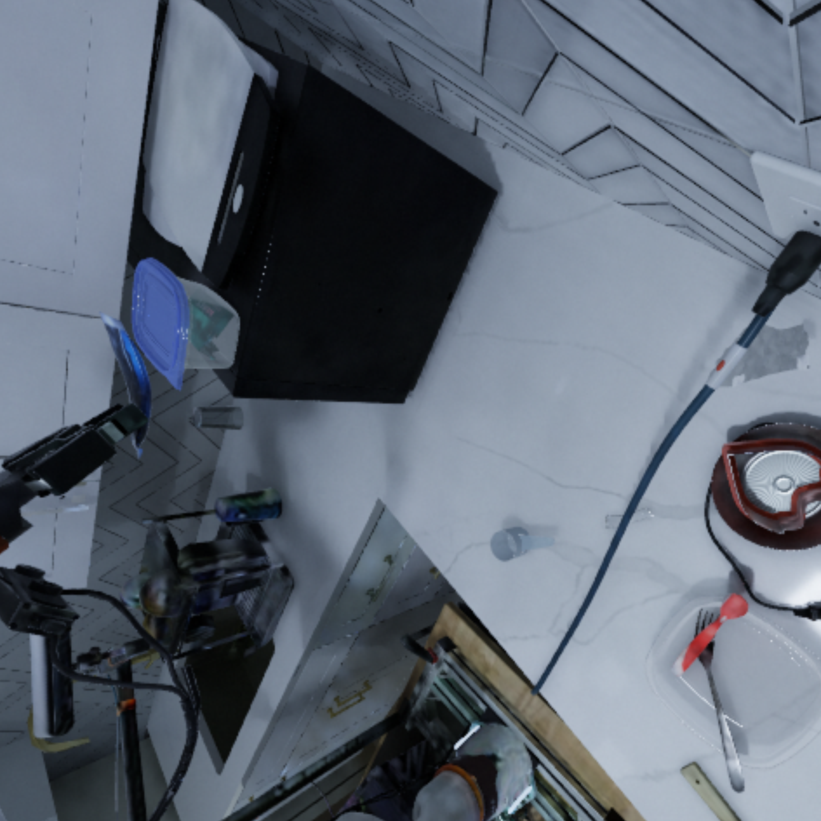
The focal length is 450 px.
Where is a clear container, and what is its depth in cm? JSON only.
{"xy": [216, 317], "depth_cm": 53.4}
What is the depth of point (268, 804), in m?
0.92
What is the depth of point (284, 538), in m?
1.18
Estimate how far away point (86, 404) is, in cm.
75.7
